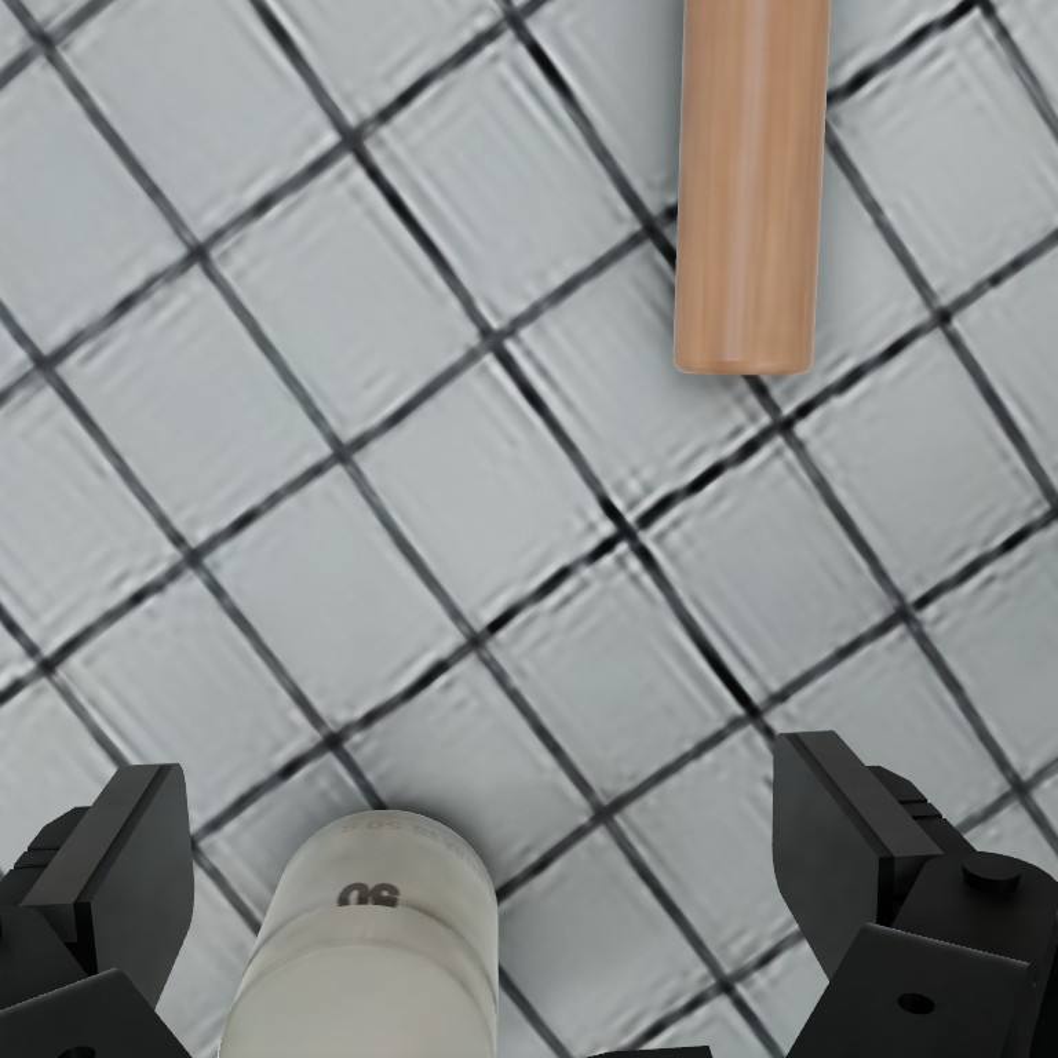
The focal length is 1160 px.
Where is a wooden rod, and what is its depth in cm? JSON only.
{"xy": [780, 113], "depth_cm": 20.0}
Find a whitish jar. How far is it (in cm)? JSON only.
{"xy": [416, 863], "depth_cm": 22.2}
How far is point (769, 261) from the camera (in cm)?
20.4
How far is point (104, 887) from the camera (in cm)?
11.4
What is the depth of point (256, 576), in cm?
23.8
